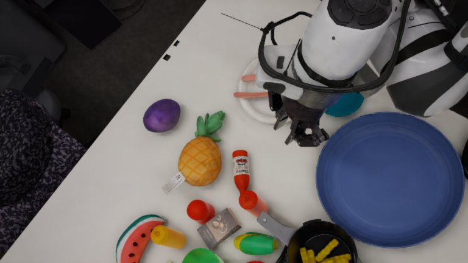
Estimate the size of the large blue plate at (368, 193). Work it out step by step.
Real size ~ 25.3 cm
Edges: (315, 179), (464, 179)
Size in pixels = 464 - 315 = 149 px
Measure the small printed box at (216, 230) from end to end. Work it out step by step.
Real size ~ 7.7 cm
Edges: (203, 240), (235, 216)
Size in pixels = sqrt((235 - 203)**2 + (240 - 216)**2) = 40 px
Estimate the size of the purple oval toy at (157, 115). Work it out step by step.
Real size ~ 7.8 cm
Edges: (143, 115), (179, 115)
Size in pixels = 179 - 143 = 36 px
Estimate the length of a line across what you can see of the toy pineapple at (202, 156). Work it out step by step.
Real size ~ 8.6 cm
Edges: (183, 147), (221, 166)
Size in pixels = sqrt((221 - 183)**2 + (166 - 147)**2) = 42 px
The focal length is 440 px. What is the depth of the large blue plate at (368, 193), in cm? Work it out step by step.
Distance = focal length * real size / size in pixels = 440 * 25.3 / 149 = 74.7 cm
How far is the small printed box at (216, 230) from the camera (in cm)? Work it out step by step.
Distance = focal length * real size / size in pixels = 440 * 7.7 / 40 = 84.7 cm
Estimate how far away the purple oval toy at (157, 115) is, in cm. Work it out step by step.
Distance = focal length * real size / size in pixels = 440 * 7.8 / 36 = 95.3 cm
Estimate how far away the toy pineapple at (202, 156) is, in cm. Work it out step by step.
Distance = focal length * real size / size in pixels = 440 * 8.6 / 42 = 90.1 cm
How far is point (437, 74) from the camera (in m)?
0.493
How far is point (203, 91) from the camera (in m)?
0.994
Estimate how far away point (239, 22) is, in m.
1.033
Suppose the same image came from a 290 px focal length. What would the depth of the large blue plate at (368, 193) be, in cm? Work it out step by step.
Distance = focal length * real size / size in pixels = 290 * 25.3 / 149 = 49.2 cm
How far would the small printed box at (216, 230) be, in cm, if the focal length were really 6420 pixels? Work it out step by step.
Distance = focal length * real size / size in pixels = 6420 * 7.7 / 40 = 1235.8 cm
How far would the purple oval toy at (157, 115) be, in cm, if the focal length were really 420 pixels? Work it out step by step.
Distance = focal length * real size / size in pixels = 420 * 7.8 / 36 = 91.0 cm
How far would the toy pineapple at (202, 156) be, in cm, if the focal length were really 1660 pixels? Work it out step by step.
Distance = focal length * real size / size in pixels = 1660 * 8.6 / 42 = 339.9 cm
